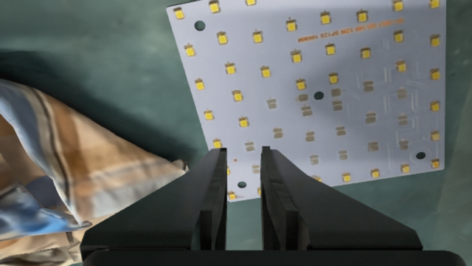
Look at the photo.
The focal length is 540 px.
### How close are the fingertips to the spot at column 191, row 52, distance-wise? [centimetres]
I'd put it at 5.4 centimetres.

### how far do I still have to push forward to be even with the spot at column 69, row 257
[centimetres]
4.8 centimetres.

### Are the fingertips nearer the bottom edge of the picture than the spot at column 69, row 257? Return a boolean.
False.

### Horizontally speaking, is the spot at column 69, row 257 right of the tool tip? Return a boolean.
false

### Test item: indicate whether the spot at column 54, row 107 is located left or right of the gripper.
The answer is left.

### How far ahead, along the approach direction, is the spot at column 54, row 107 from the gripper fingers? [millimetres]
Approximately 34 millimetres.

